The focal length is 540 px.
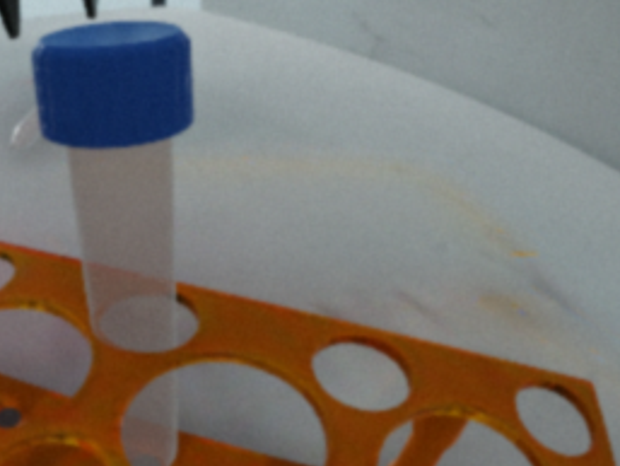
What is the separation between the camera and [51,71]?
57mm

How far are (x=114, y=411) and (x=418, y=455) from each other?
61 millimetres

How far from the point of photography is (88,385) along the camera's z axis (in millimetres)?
74

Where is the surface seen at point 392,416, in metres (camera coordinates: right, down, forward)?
(0.014, 0.028, 0.082)

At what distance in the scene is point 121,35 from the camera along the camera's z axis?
2.51 inches

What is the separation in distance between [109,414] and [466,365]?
0.064 m

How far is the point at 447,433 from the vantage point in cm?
9.4

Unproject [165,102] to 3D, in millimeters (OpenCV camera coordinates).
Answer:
(-17, -16, 63)

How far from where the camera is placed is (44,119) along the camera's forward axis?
6.2cm

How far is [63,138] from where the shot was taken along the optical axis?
6.1cm

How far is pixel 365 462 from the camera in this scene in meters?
0.073

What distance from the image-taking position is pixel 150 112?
0.204 ft

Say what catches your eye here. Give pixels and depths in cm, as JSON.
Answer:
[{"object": "blue capped test tube", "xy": [124, 242], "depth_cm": 7.2}]
